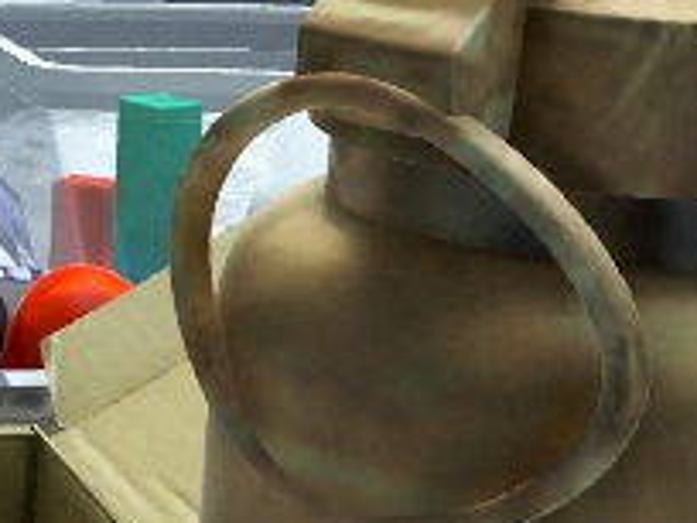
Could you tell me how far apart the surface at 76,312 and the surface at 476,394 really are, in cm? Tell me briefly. The surface at 76,312 and the surface at 476,394 are 59.1 cm apart.
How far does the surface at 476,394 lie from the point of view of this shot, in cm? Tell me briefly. The distance between the lens and the surface at 476,394 is 27.2 cm.
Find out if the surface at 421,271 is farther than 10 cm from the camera Yes.
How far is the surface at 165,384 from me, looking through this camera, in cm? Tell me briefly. In camera coordinates, the surface at 165,384 has a depth of 74.0 cm.
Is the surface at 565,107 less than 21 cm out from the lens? No.
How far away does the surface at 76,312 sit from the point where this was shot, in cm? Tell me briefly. In this image, the depth of the surface at 76,312 is roughly 85.3 cm.
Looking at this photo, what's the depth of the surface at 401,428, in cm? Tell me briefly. In camera coordinates, the surface at 401,428 has a depth of 27.6 cm.
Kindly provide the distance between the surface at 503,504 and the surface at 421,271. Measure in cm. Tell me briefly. The surface at 503,504 and the surface at 421,271 are 2.8 cm apart.
